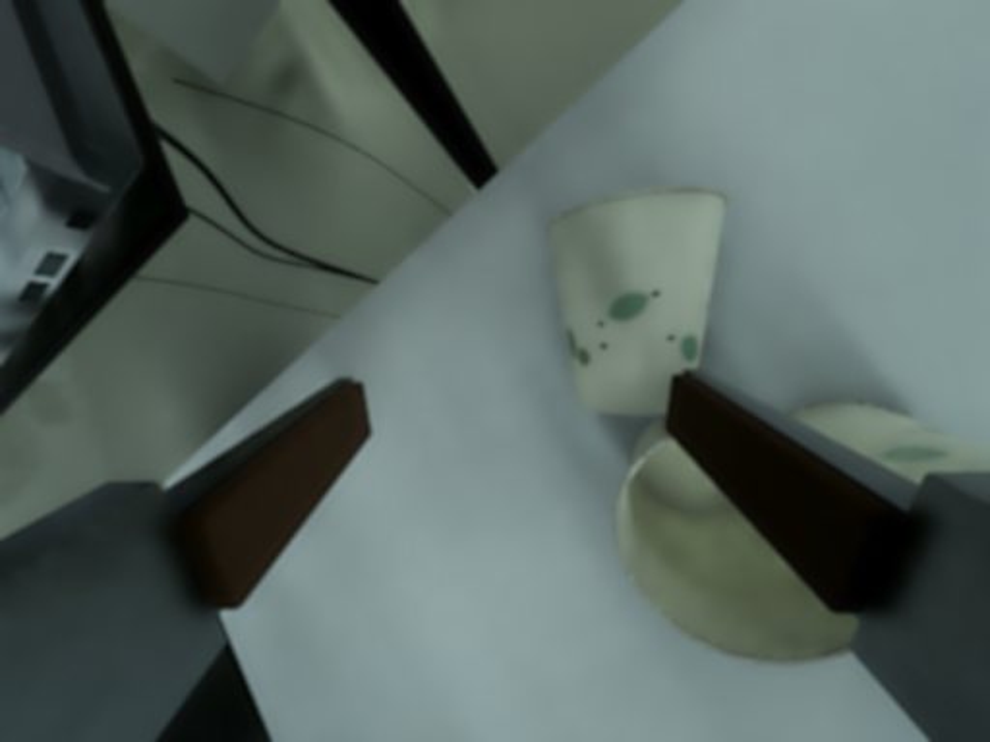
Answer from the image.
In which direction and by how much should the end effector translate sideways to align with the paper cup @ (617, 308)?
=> 0.041 metres to the right.
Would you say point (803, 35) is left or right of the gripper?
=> Right.
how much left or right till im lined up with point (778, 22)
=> 0.126 metres to the right.
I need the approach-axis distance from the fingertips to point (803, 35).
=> 0.128 metres.
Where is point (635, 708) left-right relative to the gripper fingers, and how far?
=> 0.073 metres to the right.
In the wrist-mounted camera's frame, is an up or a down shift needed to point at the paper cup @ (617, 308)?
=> Up.
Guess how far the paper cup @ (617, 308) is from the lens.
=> 0.130 metres.
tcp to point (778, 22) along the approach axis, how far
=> 0.134 metres.
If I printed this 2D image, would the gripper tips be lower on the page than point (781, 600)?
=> No.
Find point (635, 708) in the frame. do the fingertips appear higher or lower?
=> Higher.
